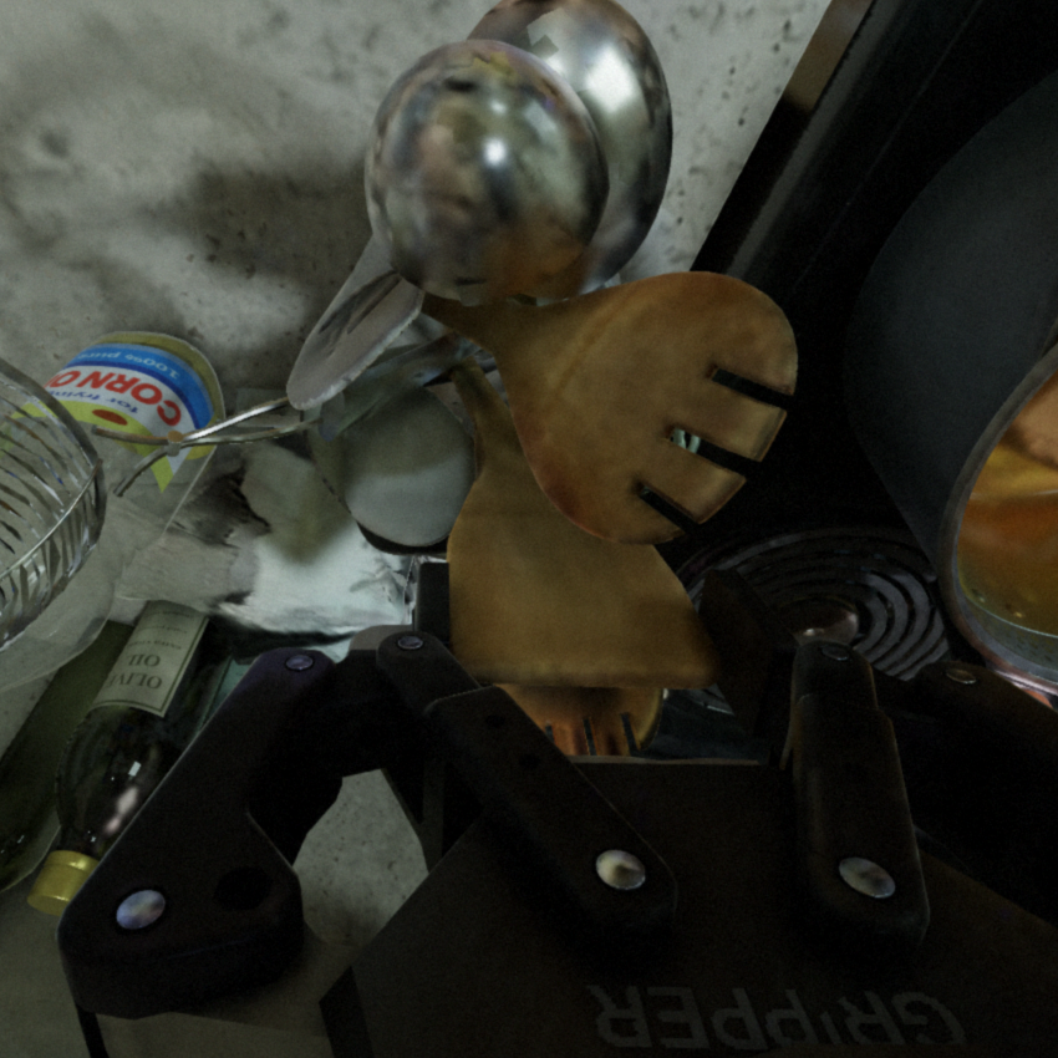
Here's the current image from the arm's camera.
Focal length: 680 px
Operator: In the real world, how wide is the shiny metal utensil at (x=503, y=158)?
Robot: 55 millimeters or so.
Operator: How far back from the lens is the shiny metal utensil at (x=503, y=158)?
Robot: It's about 142 millimeters away.
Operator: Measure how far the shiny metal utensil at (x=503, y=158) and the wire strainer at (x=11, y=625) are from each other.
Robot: The distance is about 186 millimeters.
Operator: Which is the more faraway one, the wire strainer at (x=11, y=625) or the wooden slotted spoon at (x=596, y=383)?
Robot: The wire strainer is further away.
